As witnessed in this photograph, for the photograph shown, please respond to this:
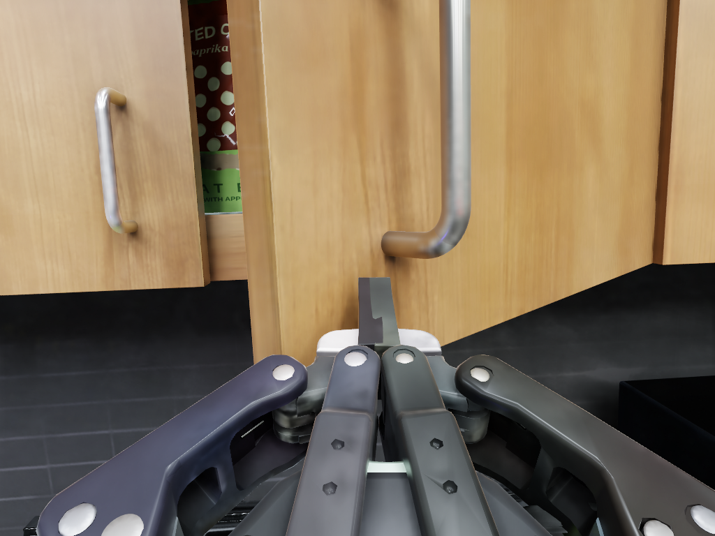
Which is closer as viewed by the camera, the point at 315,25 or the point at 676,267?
the point at 315,25

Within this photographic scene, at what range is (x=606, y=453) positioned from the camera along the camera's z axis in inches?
3.59

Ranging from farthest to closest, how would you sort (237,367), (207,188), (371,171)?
1. (237,367)
2. (207,188)
3. (371,171)

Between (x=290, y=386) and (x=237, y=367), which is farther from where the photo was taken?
(x=237, y=367)

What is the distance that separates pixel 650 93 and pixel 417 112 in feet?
0.945

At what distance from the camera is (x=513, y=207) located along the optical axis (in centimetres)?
23.4

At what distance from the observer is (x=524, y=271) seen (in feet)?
0.812

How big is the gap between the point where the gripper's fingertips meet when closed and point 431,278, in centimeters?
4.1

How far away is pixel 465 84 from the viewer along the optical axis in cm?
14.1

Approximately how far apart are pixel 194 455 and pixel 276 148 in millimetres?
87

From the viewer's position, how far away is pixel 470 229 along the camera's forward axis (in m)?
0.210

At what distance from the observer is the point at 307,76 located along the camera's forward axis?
143 millimetres

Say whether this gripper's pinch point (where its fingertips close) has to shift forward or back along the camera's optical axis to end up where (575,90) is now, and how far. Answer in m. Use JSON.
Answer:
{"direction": "forward", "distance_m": 0.109}

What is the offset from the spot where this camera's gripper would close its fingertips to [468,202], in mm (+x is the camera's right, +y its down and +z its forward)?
(29, -31, -15)

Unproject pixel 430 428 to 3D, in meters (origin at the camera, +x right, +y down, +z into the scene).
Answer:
(0.015, 0.032, 0.092)

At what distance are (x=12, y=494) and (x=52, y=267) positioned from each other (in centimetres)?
55.1

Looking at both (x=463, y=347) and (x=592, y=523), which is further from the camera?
(x=463, y=347)

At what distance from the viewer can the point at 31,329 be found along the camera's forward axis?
660mm

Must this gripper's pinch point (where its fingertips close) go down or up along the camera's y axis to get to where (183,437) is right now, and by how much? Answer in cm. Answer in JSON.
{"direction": "down", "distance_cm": 2.4}

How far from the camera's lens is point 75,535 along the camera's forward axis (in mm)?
78

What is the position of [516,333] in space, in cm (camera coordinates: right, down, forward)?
(24.3, 10.1, 70.5)

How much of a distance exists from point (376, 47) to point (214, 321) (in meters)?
0.578

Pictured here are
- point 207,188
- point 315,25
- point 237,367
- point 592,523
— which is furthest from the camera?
point 237,367

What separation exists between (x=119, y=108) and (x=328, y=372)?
0.324m

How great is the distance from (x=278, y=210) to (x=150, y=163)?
263mm

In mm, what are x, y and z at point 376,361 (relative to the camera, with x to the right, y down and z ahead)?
(5, 23, 115)

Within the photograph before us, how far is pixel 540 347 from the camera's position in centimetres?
71.0
